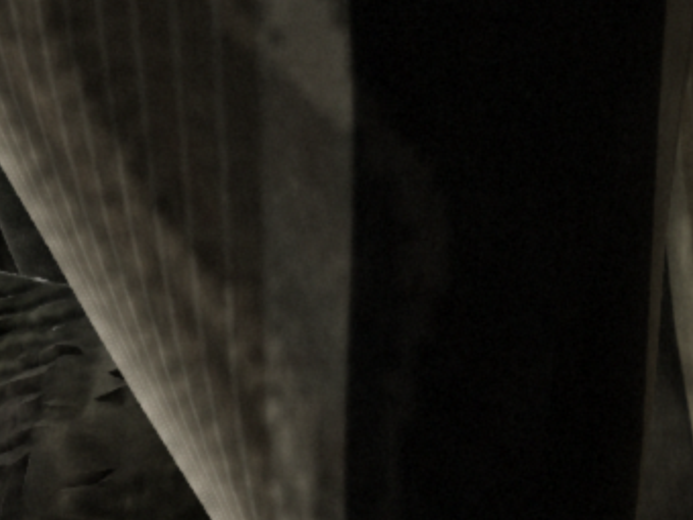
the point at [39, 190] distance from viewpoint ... 6.5 inches.
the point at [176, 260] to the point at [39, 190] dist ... 1.3 inches.
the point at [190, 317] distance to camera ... 5.6 inches.
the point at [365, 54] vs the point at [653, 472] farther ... The point at [653, 472].
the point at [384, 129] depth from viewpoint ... 4.8 inches.
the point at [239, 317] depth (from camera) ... 5.3 inches.
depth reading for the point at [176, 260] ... 5.5 inches.
